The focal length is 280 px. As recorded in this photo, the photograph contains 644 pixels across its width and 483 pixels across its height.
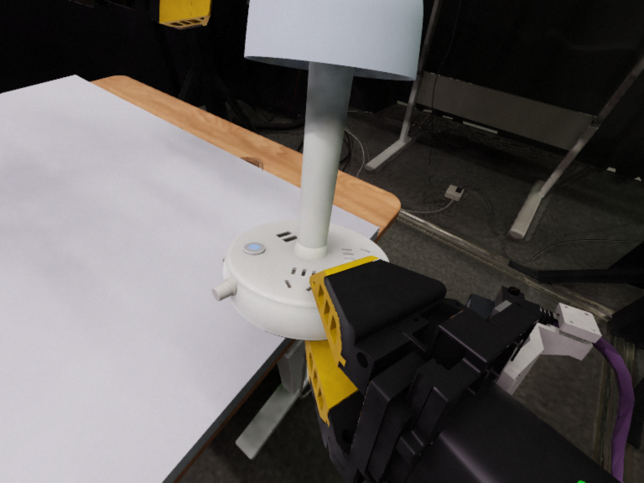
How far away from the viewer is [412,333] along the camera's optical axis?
0.113 metres

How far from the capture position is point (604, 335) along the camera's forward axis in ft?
2.990

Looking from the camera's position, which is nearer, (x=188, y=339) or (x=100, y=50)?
(x=188, y=339)

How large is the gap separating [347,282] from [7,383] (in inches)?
11.66

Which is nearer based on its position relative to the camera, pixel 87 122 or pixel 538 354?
pixel 538 354

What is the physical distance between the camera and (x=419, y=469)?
9.5 centimetres

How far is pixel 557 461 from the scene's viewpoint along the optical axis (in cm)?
8.4

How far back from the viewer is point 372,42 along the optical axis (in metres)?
0.112

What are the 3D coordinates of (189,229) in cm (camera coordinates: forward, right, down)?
(34.6, -16.2, -1.5)

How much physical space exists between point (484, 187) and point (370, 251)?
1459 millimetres

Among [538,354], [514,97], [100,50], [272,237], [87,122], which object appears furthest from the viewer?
[100,50]

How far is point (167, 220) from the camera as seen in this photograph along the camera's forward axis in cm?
35.4

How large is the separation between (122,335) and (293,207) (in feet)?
0.748

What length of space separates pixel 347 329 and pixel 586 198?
6.003ft

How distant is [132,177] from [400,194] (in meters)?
1.157

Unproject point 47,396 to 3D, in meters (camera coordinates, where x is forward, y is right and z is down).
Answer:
(0.222, -0.215, 0.121)

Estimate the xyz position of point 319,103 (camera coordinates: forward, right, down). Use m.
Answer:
(0.149, -0.002, -0.072)

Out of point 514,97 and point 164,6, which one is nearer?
point 164,6

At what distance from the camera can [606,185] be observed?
1.466 meters

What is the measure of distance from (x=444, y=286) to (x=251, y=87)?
1.645 metres

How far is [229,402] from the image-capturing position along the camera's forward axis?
224mm

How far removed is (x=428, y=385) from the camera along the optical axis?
8.3 cm

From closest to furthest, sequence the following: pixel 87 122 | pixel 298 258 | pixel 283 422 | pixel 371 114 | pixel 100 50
pixel 298 258 < pixel 87 122 < pixel 283 422 < pixel 100 50 < pixel 371 114
